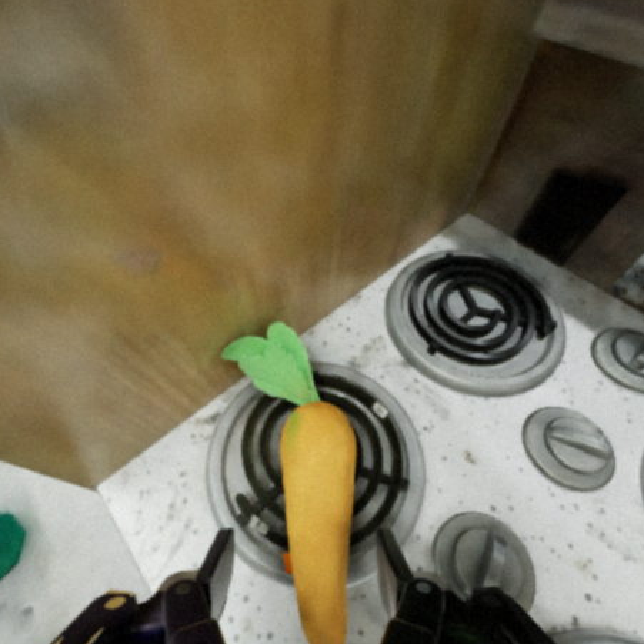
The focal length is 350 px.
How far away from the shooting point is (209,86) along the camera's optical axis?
0.113 meters

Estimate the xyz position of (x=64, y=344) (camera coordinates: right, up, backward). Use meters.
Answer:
(-0.100, -0.009, -0.133)

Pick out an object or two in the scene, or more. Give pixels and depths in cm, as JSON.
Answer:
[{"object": "carrot plush toy", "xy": [314, 437], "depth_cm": 17.1}, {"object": "hob knob", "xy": [590, 457], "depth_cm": 21.6}]

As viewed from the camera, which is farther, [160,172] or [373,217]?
[373,217]

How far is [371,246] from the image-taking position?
262 millimetres

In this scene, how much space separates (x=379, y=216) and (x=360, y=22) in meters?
0.114

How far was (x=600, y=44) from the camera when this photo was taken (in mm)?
211

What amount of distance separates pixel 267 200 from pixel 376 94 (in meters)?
0.071

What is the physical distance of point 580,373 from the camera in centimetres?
26.1

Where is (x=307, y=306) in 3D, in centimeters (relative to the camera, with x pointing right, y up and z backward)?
(-1.1, 1.1, -25.1)

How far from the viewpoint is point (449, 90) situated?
20.7cm

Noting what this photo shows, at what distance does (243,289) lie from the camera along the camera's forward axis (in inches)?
7.42

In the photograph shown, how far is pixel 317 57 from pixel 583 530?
273mm

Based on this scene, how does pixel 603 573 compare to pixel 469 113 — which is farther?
pixel 469 113

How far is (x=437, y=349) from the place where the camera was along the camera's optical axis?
0.834 ft

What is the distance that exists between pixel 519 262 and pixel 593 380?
0.117 meters

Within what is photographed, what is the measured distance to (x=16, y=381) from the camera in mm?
128

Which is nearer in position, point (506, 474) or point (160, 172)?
point (160, 172)
